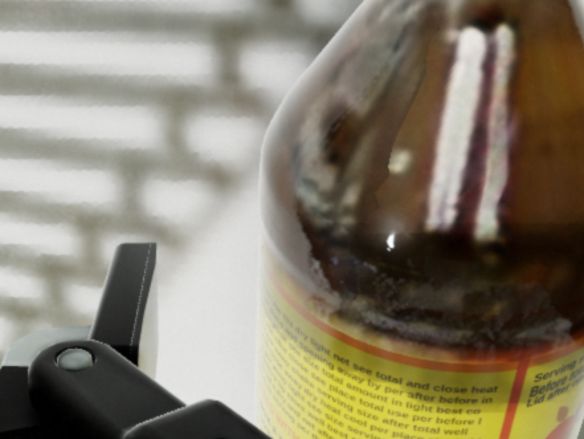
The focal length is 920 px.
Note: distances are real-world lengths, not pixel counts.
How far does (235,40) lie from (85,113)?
1.43 inches

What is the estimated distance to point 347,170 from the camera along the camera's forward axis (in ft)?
0.482

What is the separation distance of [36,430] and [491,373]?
78 millimetres

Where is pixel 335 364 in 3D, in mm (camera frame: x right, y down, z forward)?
(7, 25, 163)

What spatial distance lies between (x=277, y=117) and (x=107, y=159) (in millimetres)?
52

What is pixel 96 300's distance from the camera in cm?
22.7

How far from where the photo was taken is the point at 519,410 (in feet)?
0.536

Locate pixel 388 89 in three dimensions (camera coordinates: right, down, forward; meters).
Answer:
(0.015, -0.020, 0.144)

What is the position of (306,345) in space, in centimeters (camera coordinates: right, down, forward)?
(0.2, 2.3, 16.7)

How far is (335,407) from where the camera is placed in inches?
6.66

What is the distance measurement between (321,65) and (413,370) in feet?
0.177

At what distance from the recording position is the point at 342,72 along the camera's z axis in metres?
0.151

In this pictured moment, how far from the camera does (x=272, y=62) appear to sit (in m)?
0.193

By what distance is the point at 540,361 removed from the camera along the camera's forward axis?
0.157m

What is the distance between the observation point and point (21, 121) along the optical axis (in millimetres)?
194

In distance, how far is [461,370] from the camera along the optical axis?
0.508 ft
